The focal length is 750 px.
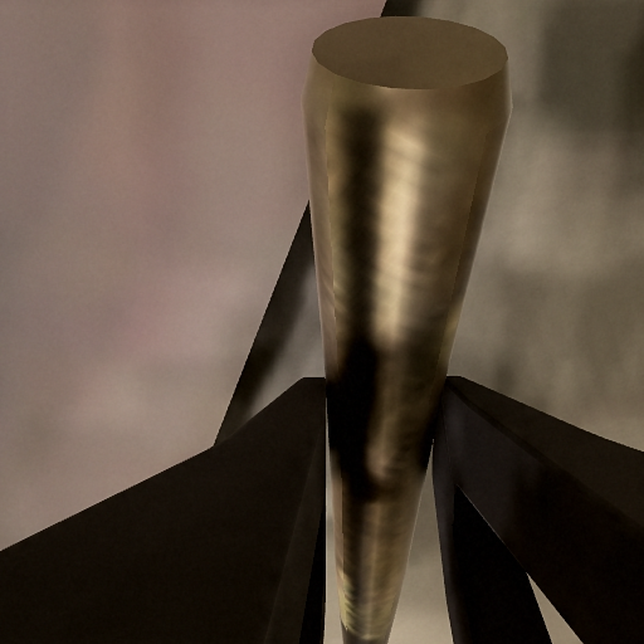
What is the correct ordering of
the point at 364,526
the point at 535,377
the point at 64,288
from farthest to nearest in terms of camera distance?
the point at 535,377 → the point at 64,288 → the point at 364,526

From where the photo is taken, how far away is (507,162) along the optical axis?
12.6 cm

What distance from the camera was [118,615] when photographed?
2.9 cm

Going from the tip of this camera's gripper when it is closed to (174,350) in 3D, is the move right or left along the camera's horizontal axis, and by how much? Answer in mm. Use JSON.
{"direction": "left", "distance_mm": 32}

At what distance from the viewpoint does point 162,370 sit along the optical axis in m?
0.128

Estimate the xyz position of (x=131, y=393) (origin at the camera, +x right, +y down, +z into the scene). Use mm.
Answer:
(-33, 12, 131)

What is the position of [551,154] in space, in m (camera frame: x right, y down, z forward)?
(0.038, -0.028, 0.125)

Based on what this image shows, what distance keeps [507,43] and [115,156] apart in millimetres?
61

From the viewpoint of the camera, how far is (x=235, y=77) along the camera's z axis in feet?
0.317

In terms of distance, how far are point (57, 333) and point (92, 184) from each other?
0.029 m

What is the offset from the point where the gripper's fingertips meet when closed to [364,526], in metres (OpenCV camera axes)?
(-0.002, 0.013, 0.002)

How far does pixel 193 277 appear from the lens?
0.380ft

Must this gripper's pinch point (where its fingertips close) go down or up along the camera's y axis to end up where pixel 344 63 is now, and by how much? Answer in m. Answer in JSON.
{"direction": "up", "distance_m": 0.033}

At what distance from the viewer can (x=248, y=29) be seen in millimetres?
93

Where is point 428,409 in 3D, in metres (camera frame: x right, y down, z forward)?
(0.012, 0.010, 0.082)

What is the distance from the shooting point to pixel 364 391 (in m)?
0.079

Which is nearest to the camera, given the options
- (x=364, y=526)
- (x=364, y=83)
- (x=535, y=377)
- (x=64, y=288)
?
(x=364, y=83)

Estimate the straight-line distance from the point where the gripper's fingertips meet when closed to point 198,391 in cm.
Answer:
4.7

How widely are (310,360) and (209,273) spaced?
4.3 centimetres

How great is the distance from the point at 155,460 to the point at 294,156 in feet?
0.222

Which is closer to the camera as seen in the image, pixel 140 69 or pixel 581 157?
pixel 140 69

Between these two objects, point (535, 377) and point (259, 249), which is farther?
point (535, 377)

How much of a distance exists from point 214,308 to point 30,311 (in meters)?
0.029

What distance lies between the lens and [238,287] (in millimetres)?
117

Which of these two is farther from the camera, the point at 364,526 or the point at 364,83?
the point at 364,526

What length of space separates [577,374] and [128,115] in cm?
10.3

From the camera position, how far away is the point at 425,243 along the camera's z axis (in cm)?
6.4
